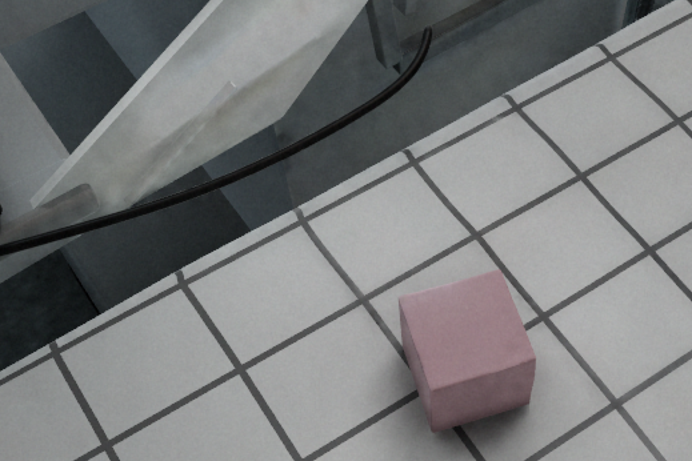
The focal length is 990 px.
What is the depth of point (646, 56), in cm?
40.1
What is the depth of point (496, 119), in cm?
38.3
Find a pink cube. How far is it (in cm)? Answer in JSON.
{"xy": [451, 372], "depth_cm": 29.3}
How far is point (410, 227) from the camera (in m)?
0.358
